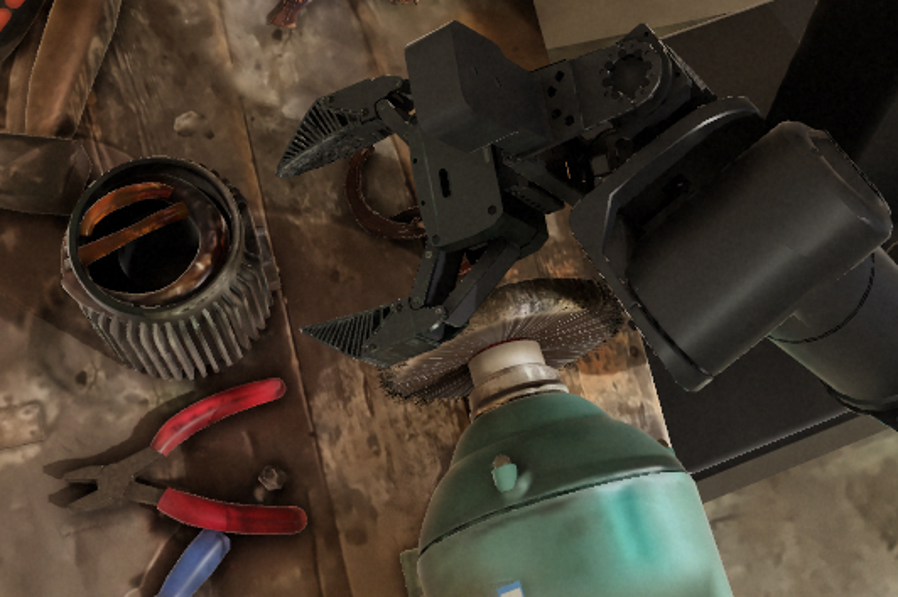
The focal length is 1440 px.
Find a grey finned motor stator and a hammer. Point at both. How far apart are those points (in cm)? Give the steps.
Grey finned motor stator: pixel (181, 319), depth ≈ 99.3 cm
Hammer: pixel (31, 181), depth ≈ 108.7 cm
Gap across the image ≈ 17.4 cm
Depth gap = 108.7 − 99.3 = 9.4 cm
Straight-line distance = √(gap across the image² + depth gap²) = √(17.4² + 9.4²) = 19.8 cm
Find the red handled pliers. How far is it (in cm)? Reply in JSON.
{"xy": [237, 520], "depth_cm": 103.0}
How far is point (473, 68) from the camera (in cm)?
65.6
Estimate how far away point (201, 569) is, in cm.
102.7
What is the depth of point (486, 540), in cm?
83.5
